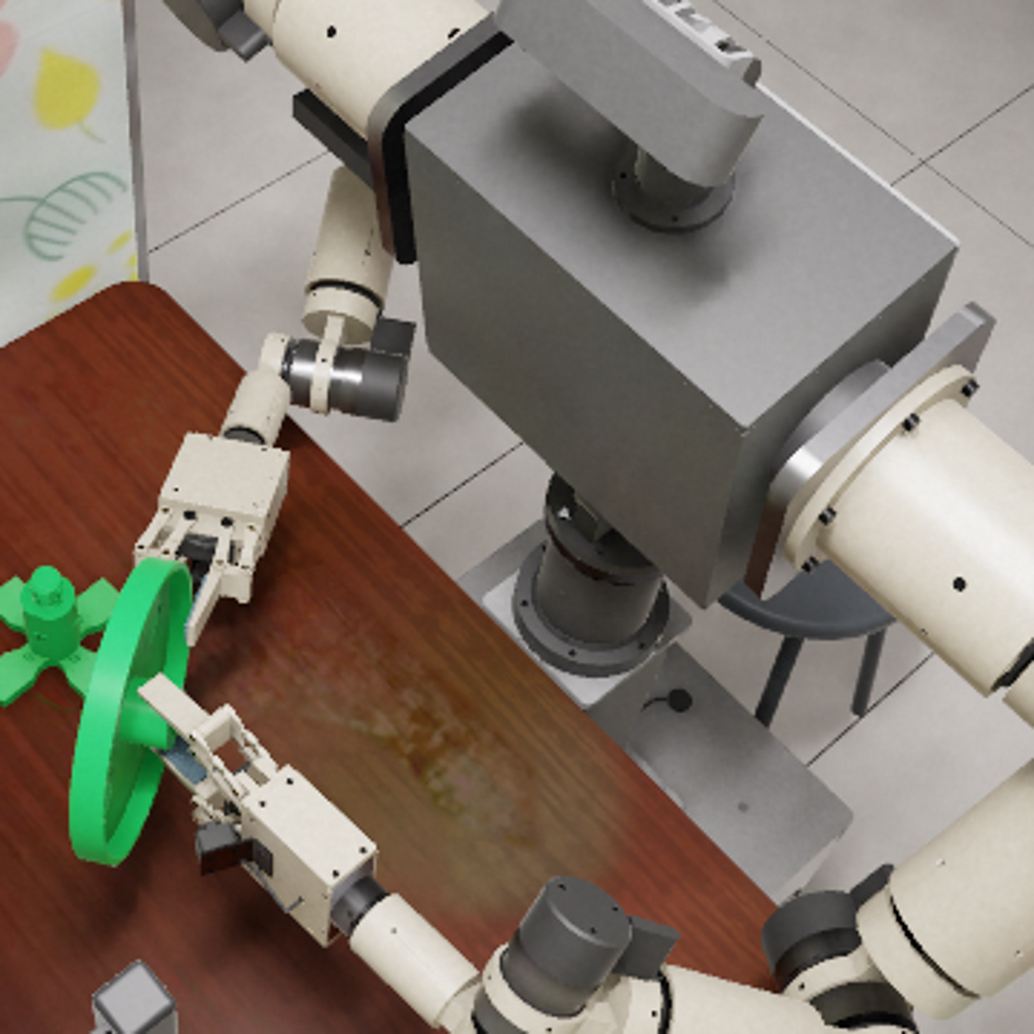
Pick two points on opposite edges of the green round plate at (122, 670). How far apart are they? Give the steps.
Physical size ~ 19.5 cm
Opposite edges: (99, 861), (165, 560)
Size in pixels = sqrt((165 - 99)**2 + (861 - 560)**2) = 308 px
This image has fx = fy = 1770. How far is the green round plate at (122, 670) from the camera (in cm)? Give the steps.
Distance = focal length * physical size / size in pixels = 1770 * 19.5 / 308 = 112.1 cm
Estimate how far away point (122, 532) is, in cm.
150.9
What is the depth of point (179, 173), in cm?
273.5
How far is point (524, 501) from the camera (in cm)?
246.5
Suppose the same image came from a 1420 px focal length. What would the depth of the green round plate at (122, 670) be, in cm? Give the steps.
Distance = focal length * physical size / size in pixels = 1420 * 19.5 / 308 = 89.9 cm
